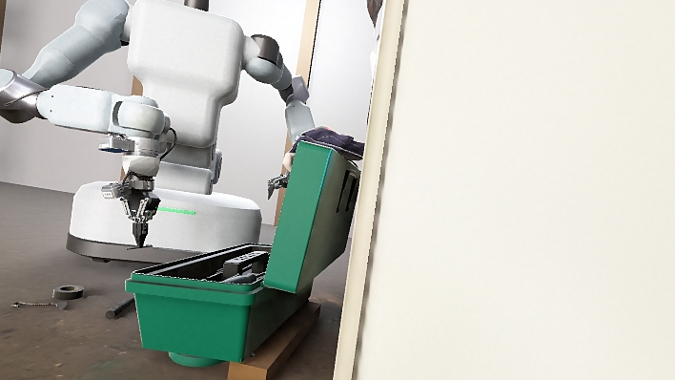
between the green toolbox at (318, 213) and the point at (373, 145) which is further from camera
the green toolbox at (318, 213)
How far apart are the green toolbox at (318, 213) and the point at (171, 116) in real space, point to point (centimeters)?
70.2 centimetres
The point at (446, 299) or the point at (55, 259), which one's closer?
the point at (446, 299)
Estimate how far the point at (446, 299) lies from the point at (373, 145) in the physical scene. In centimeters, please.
13.0 centimetres
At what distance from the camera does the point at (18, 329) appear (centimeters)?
62.7 centimetres
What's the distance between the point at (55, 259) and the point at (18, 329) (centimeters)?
57.4 centimetres
